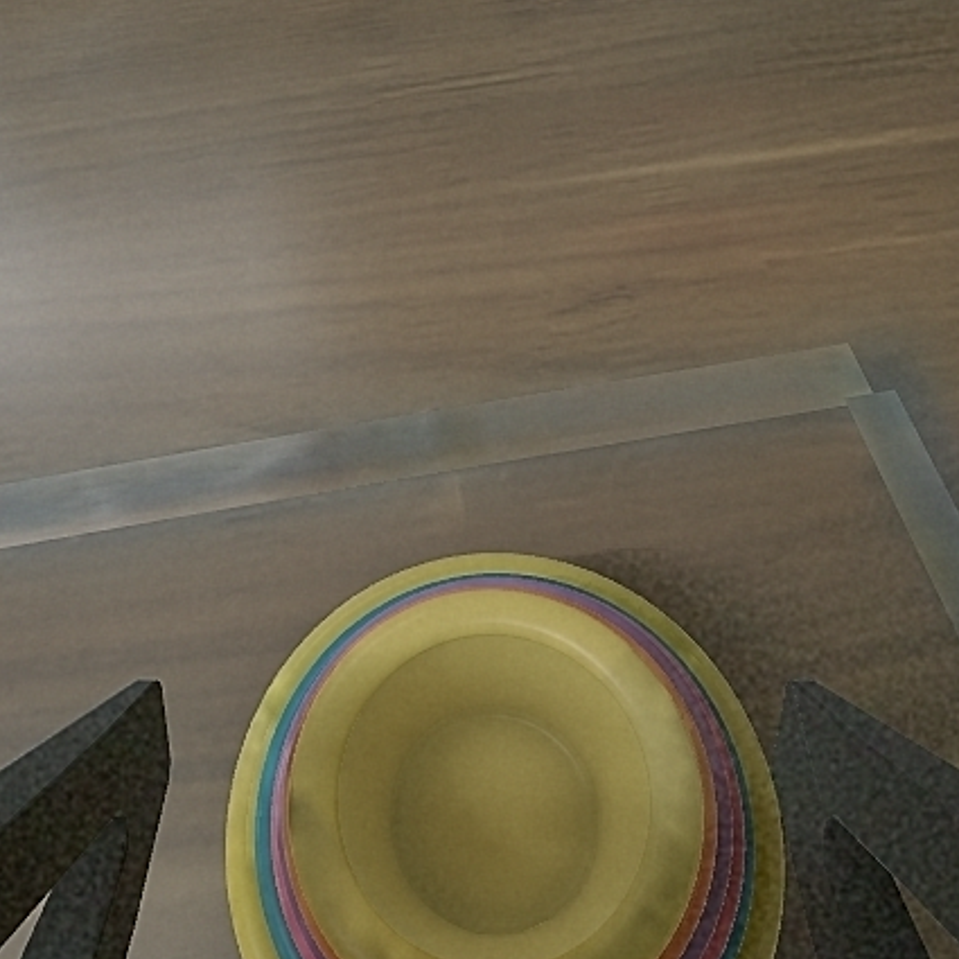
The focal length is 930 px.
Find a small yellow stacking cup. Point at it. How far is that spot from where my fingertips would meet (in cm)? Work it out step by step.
Where the fingertips would meet: pixel (468, 724), depth ~ 11.1 cm
Small yellow stacking cup: pixel (447, 822), depth ~ 14.8 cm
Forward = object depth - fingertip depth = 14.8 - 11.1 = 3.7 cm
Right of the fingertips ~ -0.2 cm
Down from the fingertips ~ 3.0 cm
Straight-line distance = sqrt(forward**2 + right**2 + down**2) = sqrt(3.7**2 + (-0.2)**2 + 3.0**2) = 4.8 cm
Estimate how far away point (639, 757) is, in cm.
12.9
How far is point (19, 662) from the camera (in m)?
0.21
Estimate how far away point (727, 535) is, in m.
0.22
